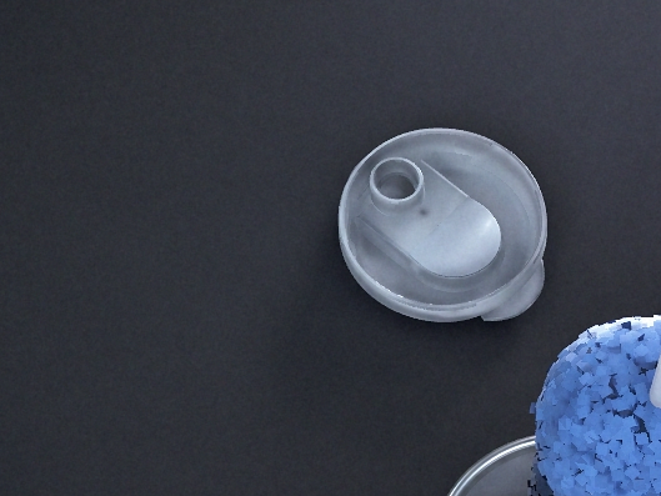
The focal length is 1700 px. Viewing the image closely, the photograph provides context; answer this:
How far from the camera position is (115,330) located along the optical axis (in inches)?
27.59

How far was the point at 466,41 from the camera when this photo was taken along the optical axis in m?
0.765

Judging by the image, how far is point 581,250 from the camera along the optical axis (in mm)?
709

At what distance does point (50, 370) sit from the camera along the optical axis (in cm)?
69.3

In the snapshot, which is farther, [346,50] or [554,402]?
[346,50]

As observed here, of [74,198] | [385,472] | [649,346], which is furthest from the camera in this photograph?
[74,198]

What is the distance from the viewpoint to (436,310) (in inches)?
26.59

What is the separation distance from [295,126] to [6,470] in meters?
0.195

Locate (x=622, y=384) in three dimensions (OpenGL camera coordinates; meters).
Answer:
(0.073, -0.034, -0.426)

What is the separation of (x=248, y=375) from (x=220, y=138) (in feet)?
0.382

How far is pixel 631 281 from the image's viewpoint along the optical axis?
0.701m

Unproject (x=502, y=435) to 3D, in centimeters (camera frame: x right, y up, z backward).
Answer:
(6.8, -7.4, -67.0)

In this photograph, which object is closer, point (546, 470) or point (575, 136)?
point (546, 470)

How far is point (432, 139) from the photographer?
2.360ft

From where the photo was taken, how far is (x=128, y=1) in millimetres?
785

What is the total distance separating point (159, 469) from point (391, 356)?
10.4 cm

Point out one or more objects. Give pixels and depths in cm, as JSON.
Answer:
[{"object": "plastic mug lid", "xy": [434, 223], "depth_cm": 70.6}, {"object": "cleaning brush", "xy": [634, 461], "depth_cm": 41.9}]

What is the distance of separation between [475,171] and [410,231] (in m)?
0.044
